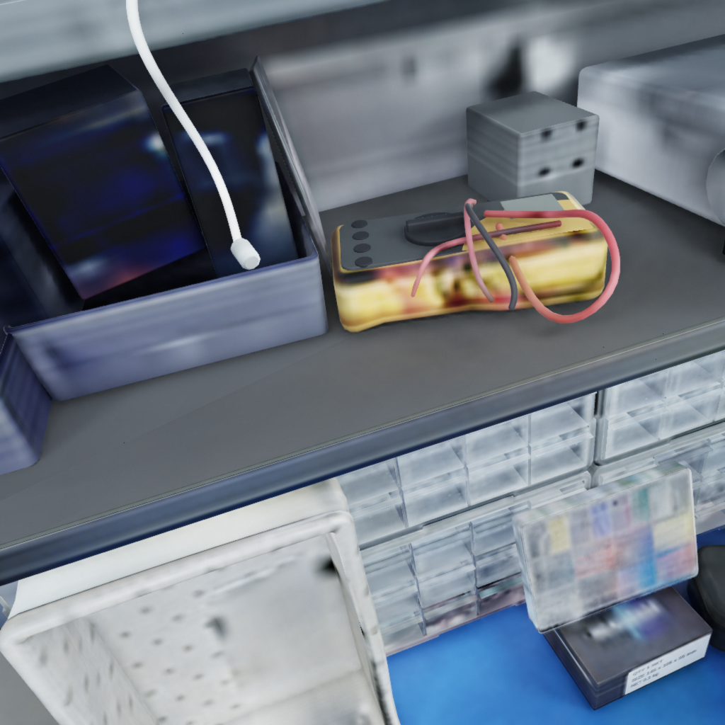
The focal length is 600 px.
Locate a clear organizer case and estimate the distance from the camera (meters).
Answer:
(574, 534), 0.602 meters

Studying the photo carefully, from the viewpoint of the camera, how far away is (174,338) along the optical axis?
386mm

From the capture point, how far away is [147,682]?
1.874 ft

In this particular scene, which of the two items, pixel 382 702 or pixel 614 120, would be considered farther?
pixel 382 702

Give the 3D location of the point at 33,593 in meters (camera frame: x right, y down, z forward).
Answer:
(-0.224, 0.158, 0.410)

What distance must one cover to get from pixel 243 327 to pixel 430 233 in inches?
5.40

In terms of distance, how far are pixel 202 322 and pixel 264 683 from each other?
433 mm

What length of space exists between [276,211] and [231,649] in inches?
16.78

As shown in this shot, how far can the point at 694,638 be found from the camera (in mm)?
605

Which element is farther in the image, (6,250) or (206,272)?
(206,272)

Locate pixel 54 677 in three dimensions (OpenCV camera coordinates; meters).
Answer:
(-0.216, 0.220, 0.421)

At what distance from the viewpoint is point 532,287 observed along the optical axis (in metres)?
0.388

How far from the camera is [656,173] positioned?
469 mm

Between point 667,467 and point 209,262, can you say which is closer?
point 209,262

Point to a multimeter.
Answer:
(463,257)

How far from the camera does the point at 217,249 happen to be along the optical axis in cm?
40.3

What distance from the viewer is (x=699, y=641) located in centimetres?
61.0

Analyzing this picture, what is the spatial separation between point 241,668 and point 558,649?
337 mm

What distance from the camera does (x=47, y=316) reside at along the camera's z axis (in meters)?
0.363
